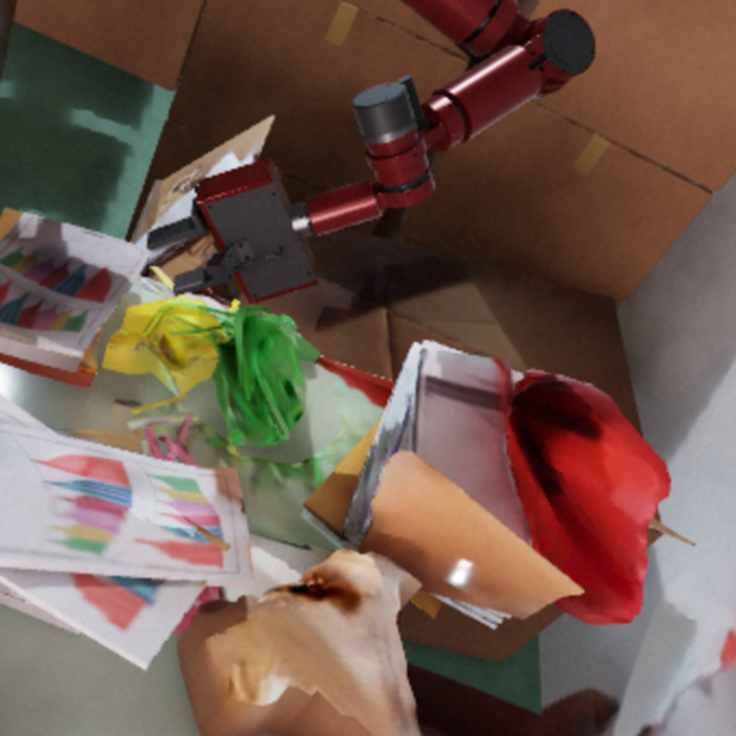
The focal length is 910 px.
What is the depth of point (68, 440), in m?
0.85
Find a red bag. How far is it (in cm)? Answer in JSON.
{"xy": [592, 509], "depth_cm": 100.3}
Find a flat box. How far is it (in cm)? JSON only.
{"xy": [40, 258], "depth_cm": 107.1}
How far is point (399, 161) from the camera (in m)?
0.93
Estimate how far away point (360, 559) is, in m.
0.88
